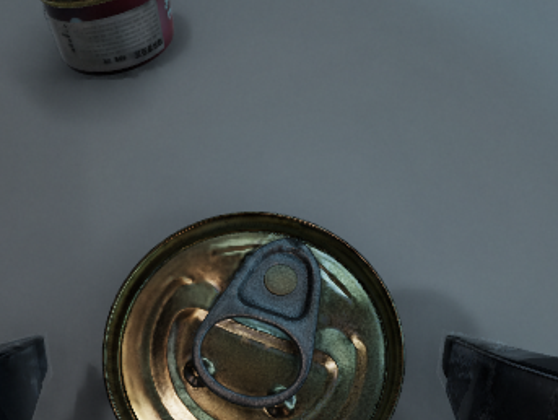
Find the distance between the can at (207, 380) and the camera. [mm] Estimated at 70mm.
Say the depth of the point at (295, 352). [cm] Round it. I'd say 8cm.
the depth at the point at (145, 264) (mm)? Somewhere near 79mm.
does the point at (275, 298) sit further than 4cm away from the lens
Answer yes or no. Yes
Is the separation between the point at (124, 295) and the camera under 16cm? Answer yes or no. Yes
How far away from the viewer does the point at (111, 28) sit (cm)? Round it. Its depth is about 14cm.
